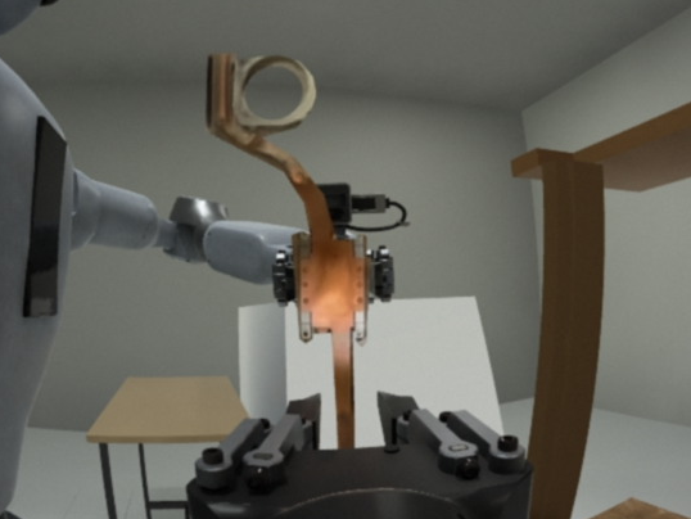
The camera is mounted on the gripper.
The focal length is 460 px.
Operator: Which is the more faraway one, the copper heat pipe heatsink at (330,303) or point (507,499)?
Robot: copper heat pipe heatsink at (330,303)
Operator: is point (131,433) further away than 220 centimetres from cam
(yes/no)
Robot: no
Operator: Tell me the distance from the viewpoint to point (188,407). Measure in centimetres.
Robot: 127.2
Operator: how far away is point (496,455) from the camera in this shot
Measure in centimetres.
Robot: 10.9
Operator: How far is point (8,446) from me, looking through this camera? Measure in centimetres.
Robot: 26.4
